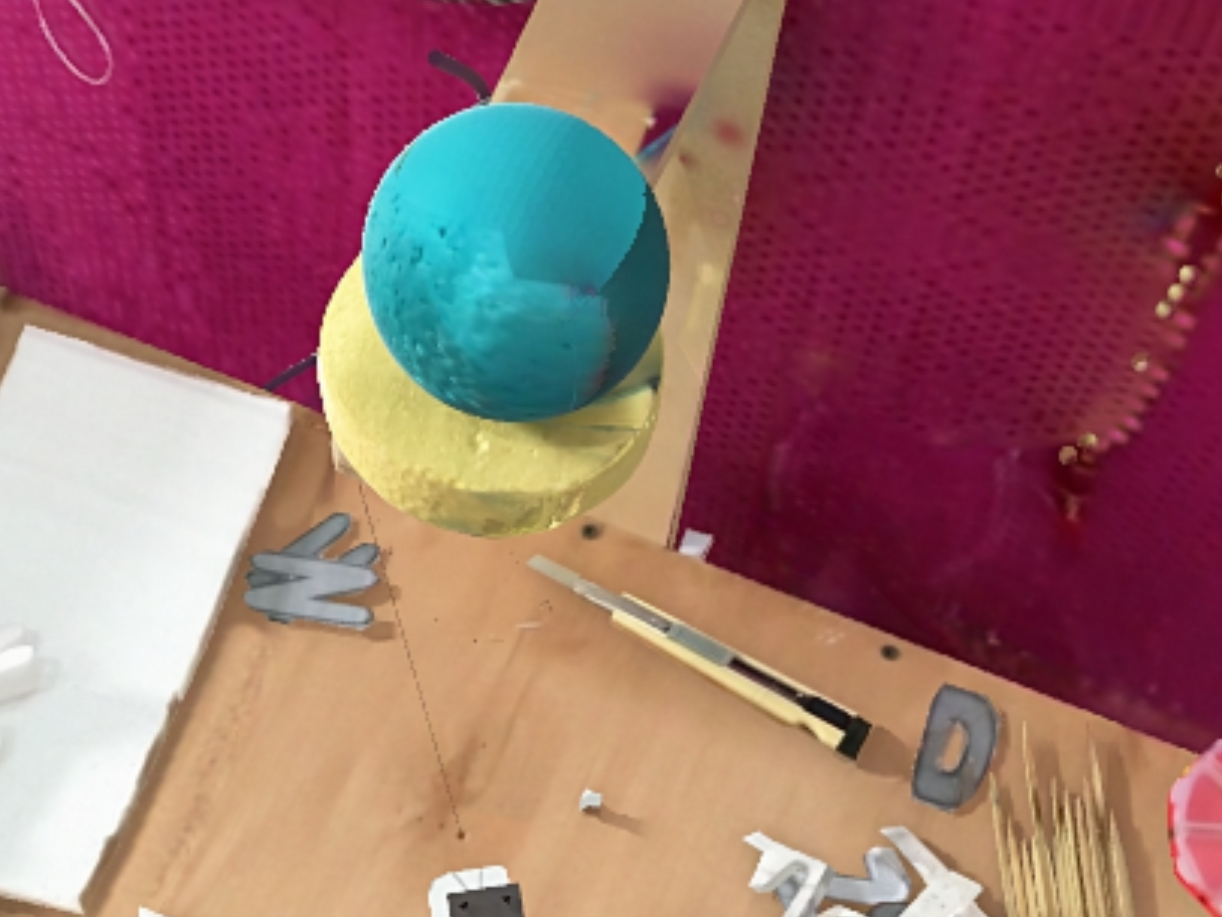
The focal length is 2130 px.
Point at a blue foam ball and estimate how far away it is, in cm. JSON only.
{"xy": [514, 239], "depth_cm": 53.7}
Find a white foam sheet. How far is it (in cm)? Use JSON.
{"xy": [116, 574], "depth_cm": 96.0}
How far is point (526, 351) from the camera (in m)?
0.550
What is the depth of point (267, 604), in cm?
97.1
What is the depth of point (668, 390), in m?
0.920
